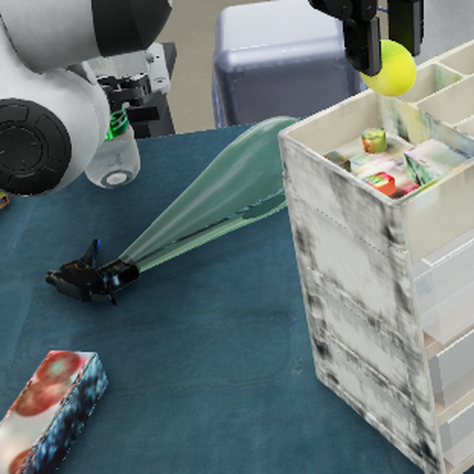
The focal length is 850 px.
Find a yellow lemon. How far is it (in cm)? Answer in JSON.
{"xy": [401, 70], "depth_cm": 51.6}
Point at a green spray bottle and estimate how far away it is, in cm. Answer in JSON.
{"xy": [233, 176], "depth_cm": 87.5}
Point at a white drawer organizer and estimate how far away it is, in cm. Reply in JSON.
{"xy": [398, 336], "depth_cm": 57.7}
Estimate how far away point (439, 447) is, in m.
0.614
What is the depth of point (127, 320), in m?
0.818
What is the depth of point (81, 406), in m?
0.710
